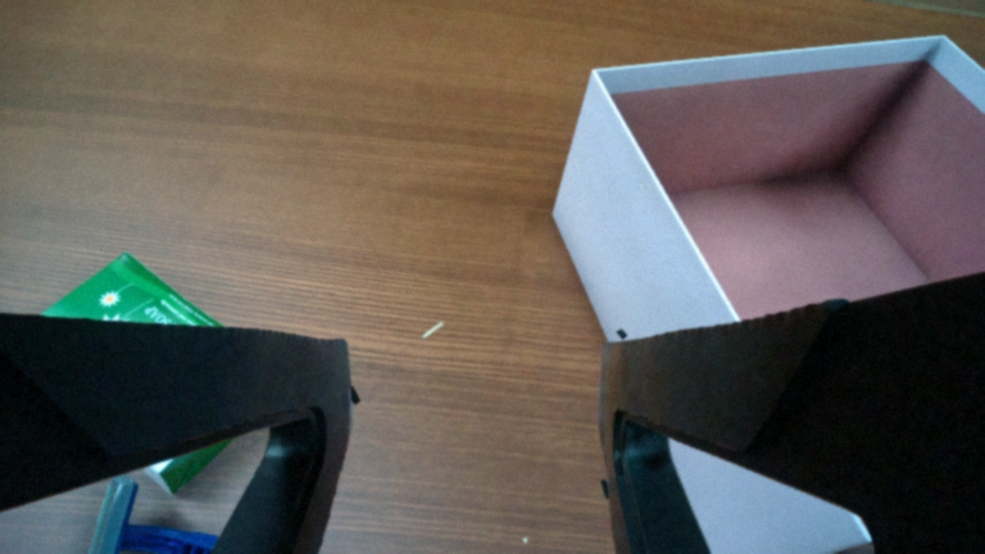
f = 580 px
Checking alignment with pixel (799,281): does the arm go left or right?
right
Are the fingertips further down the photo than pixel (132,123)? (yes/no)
Yes.
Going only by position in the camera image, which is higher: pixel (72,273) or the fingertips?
Pixel (72,273).
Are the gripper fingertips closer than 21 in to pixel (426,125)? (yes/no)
Yes.
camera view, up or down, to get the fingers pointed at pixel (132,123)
up
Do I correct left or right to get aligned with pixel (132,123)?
left
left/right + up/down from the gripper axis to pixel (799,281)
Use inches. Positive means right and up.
6.5, -1.5
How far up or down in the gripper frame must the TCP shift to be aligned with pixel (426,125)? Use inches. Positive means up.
1.6
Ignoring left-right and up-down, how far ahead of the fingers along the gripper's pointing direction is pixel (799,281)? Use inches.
8.5
